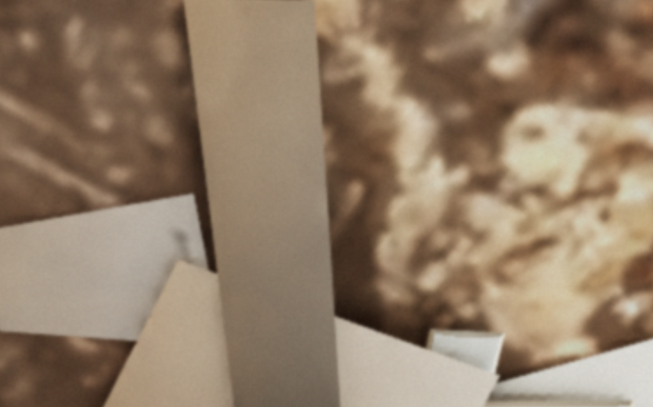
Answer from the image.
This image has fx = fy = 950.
The range from the camera to the point at (288,150) is 18.8 cm.
The camera depth at the long narrow offcut at (284,275) is 19.7 cm.
Relative to the camera, the point at (599,364) sits at a depth of 21.9 cm.
The range from the camera to the point at (291,173) is 18.9 cm.
The point at (312,164) lies at a distance from the long narrow offcut at (284,275) of about 2.5 cm.
